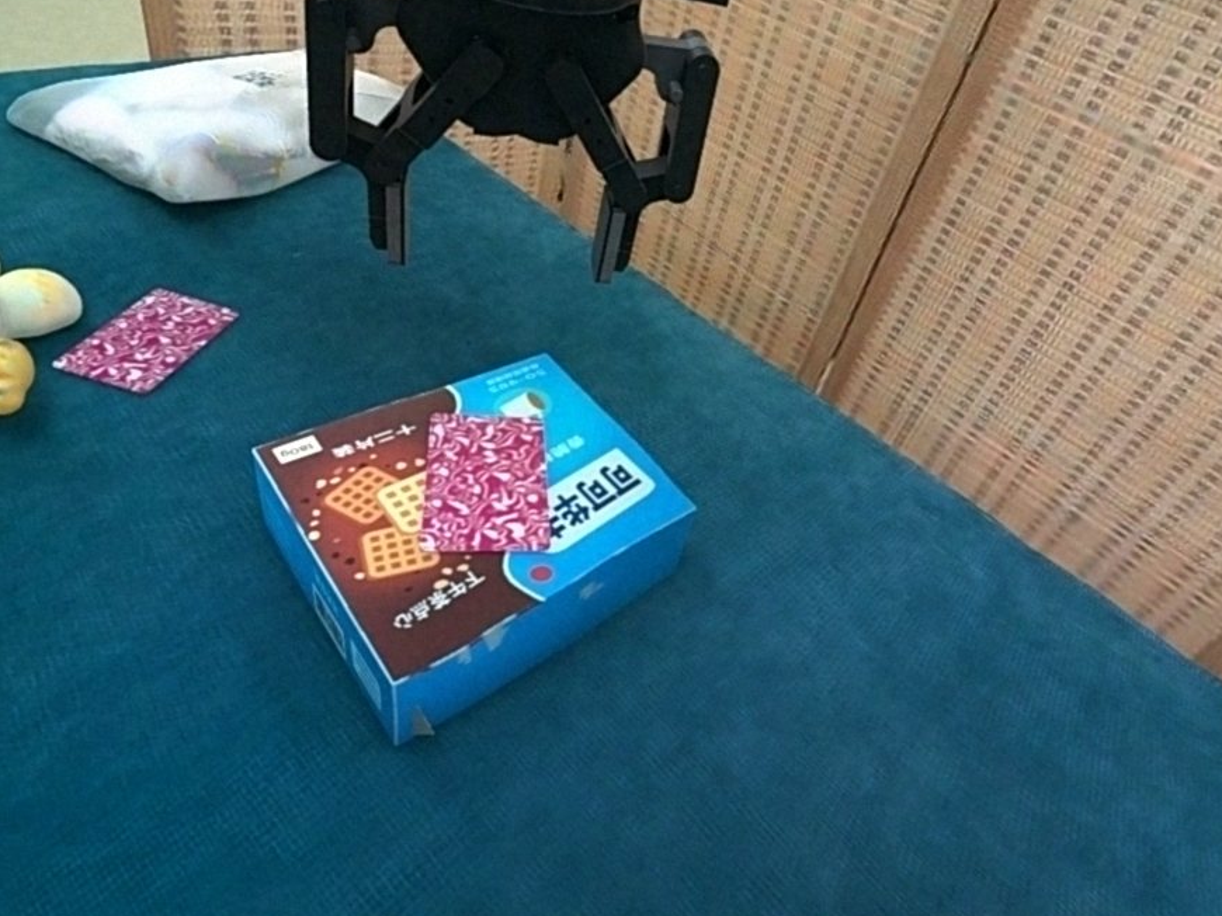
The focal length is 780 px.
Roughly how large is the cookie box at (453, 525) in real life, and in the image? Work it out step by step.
True span ≈ 17.1 cm
Edges: (313, 609), (620, 426)
Span in the image = √((620 - 313)² + (609 - 426)²) = 357 px
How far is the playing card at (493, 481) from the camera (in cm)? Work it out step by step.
True span ≈ 5.6 cm
Edges: (425, 481), (546, 481)
Span in the image = 546 - 425 = 121 px
Distance = focal length × true span / span in the image = 780 × 5.6 / 121 = 36.1 cm
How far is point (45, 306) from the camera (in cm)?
44.6
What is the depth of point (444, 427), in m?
0.396
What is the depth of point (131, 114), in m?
0.593
